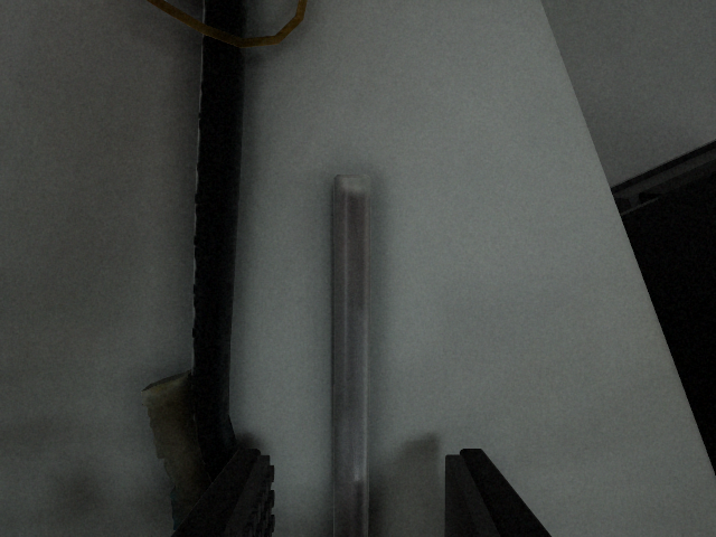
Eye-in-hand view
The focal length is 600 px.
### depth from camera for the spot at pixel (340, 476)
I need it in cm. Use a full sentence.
The distance between the lens and the spot at pixel (340, 476) is 14 cm.

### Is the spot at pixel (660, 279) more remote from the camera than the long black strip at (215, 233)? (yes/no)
yes

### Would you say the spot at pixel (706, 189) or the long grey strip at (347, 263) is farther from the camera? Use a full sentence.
Between the spot at pixel (706, 189) and the long grey strip at (347, 263), the greater distance from the camera belongs to the spot at pixel (706, 189).

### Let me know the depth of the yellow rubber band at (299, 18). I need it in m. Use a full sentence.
In camera coordinates, the yellow rubber band at (299, 18) has a depth of 0.13 m.

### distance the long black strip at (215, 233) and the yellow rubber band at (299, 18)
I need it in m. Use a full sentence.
The real-world distance between the long black strip at (215, 233) and the yellow rubber band at (299, 18) is approximately 0.05 m.

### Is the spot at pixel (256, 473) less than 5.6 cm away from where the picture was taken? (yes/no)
no

